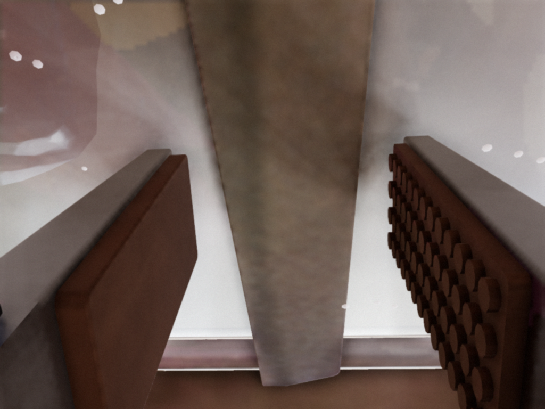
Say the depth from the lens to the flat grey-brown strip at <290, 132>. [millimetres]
Depth: 98 mm.
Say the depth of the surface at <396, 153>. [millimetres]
Depth: 95 mm.
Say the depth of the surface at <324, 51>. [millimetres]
Depth: 87 mm.
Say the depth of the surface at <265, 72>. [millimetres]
Depth: 89 mm.
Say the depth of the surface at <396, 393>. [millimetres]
Depth: 171 mm.
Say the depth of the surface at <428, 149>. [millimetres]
Depth: 88 mm.
